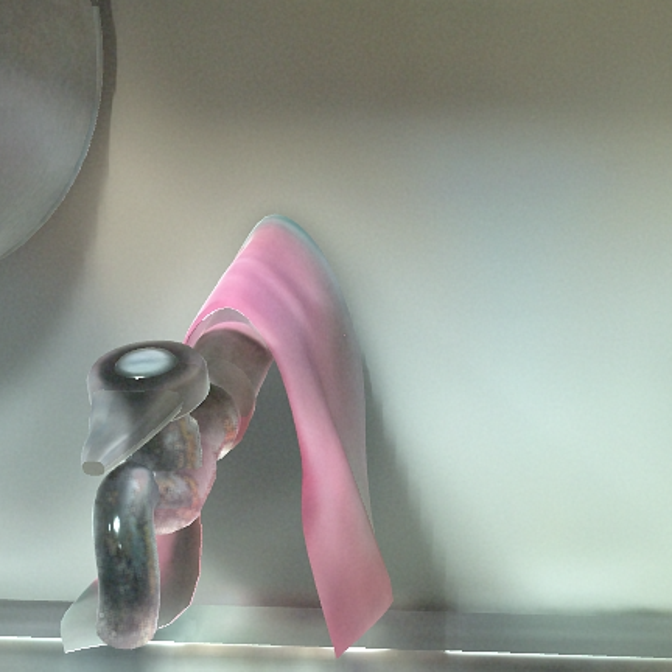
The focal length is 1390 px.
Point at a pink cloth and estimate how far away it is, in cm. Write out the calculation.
Position in the image: (305, 316)
Opposite edges: (234, 260), (388, 574)
Span in the image = √((388 − 234)² + (574 − 260)²) = 350 px
Physical span ≈ 15.6 cm
Depth = focal length × physical span / span in the image = 1390 × 15.6 / 350 = 62.0 cm
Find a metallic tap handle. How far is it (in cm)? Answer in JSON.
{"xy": [168, 377], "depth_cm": 43.8}
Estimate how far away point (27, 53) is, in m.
0.56
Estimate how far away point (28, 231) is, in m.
0.63
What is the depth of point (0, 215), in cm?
60.3
